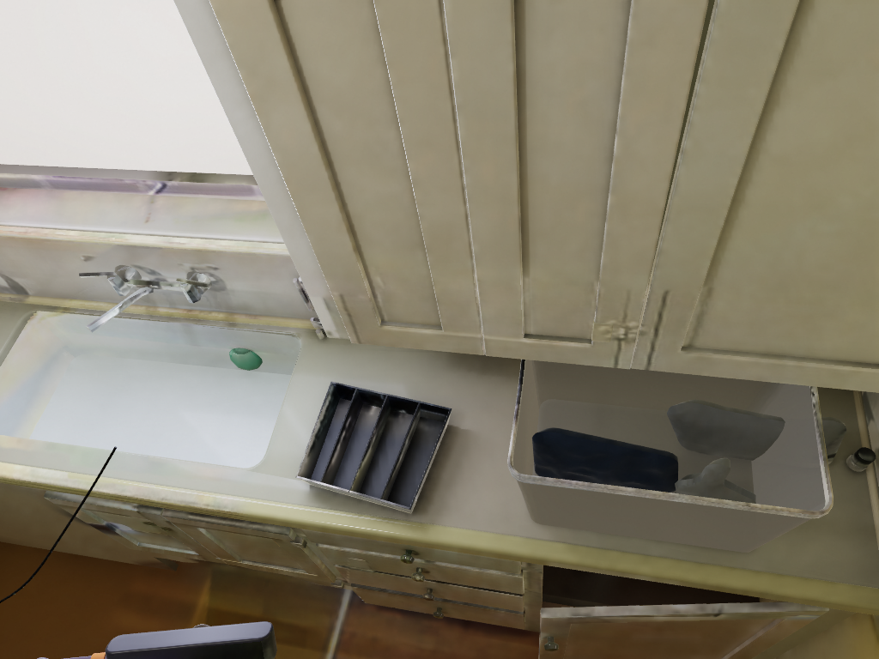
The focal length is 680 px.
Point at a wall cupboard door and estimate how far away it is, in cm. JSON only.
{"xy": [556, 142], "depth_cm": 67.7}
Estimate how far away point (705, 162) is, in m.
0.66
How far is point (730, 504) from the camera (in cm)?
94.6
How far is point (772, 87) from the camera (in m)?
0.59
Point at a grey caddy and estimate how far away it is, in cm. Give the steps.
Position in the image: (368, 459)
Endpoints: (314, 427), (432, 461)
Apparent span = √((432 - 314)² + (461 - 427)²) = 123 px
Actual span ≈ 24.3 cm
Depth = focal length · actual span / apparent span = 680 · 24.3 / 123 = 134.3 cm
